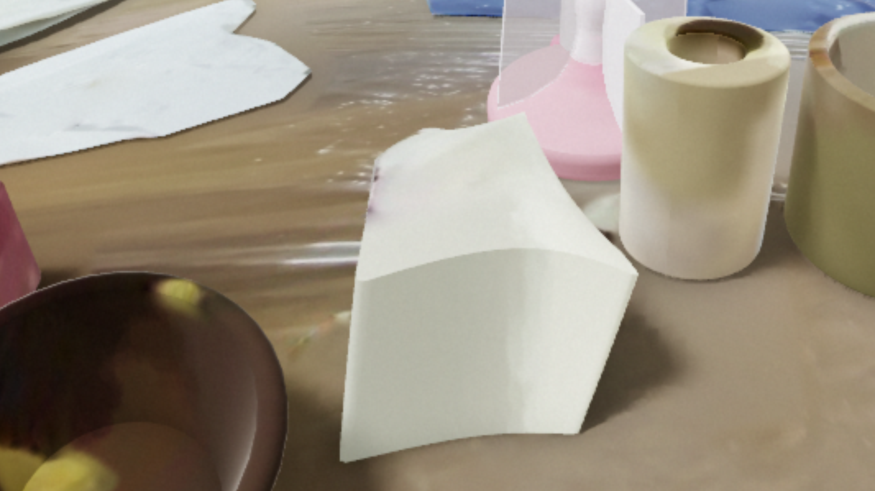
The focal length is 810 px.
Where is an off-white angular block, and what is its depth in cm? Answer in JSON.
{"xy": [522, 344], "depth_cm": 20.8}
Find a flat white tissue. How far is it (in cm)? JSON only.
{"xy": [46, 119], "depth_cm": 37.7}
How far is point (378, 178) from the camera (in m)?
0.224
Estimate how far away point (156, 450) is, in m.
0.198
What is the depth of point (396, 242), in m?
0.201
